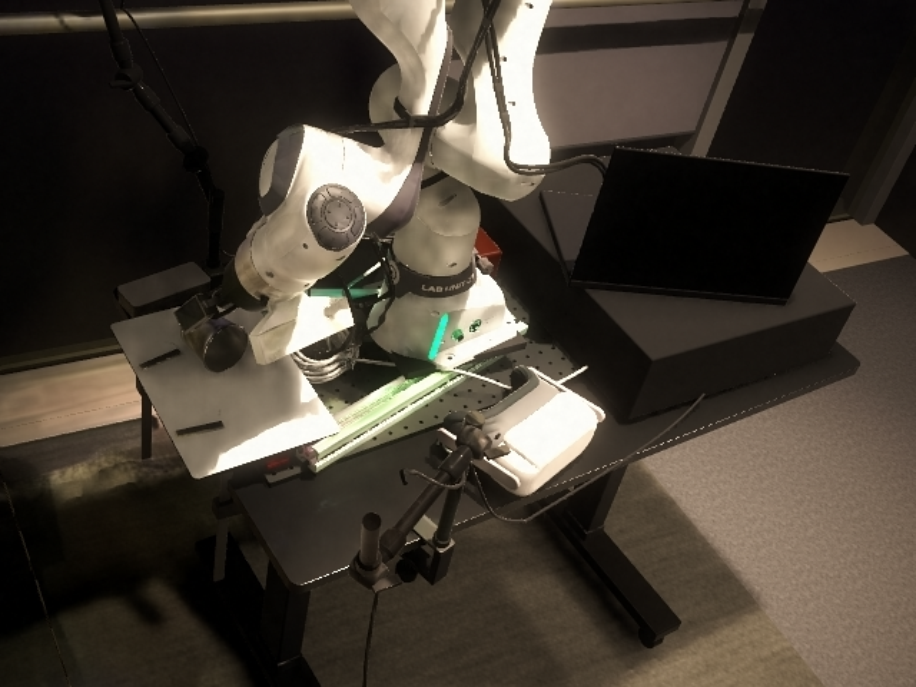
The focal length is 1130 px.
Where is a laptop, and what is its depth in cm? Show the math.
Position in the image: (659, 218)
Endpoints: (544, 211), (818, 239)
Size in pixels = sqrt((818 - 544)^2 + (239 - 211)^2) = 275 px
Actual size: about 41.7 cm
Depth = focal length * actual size / size in pixels = 1130 * 41.7 / 275 = 171.3 cm
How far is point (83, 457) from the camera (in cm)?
238.0
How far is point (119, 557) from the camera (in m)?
2.21
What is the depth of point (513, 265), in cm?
181.9
